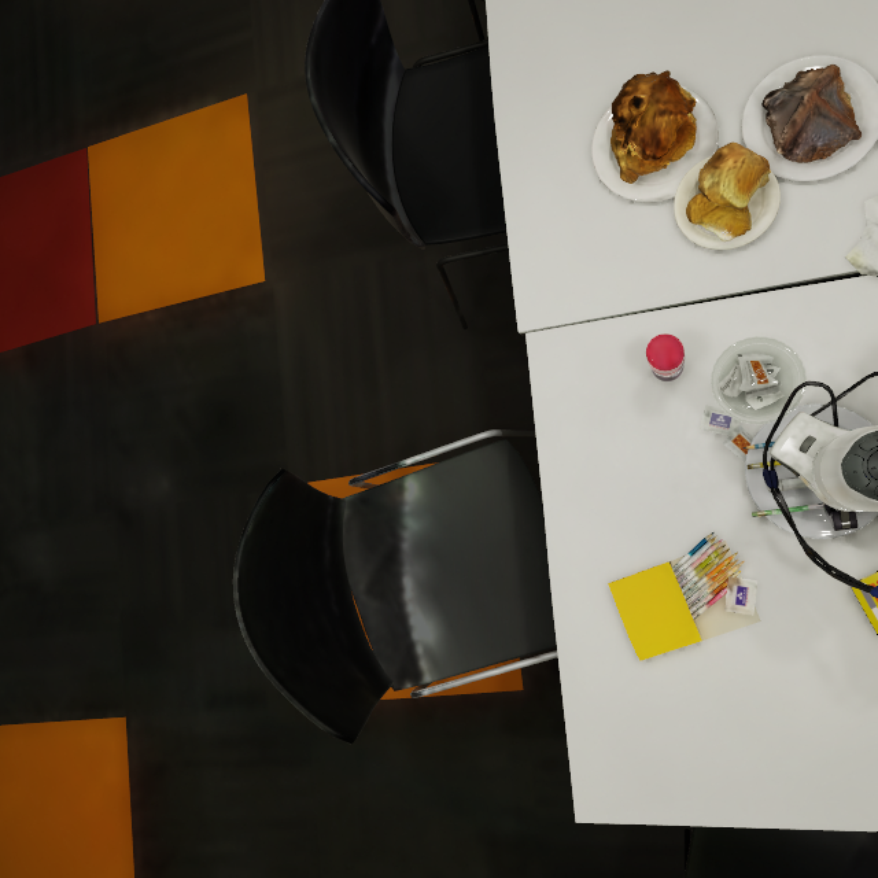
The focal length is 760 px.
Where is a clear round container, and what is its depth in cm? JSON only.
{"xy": [746, 366], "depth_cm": 103.8}
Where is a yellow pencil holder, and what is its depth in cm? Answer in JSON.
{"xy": [644, 608], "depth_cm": 112.2}
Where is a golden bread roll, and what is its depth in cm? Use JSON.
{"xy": [737, 180], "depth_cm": 107.8}
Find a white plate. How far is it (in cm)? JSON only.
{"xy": [752, 115], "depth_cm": 113.8}
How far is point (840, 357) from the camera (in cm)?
108.1
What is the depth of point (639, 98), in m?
1.11
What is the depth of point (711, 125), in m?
1.15
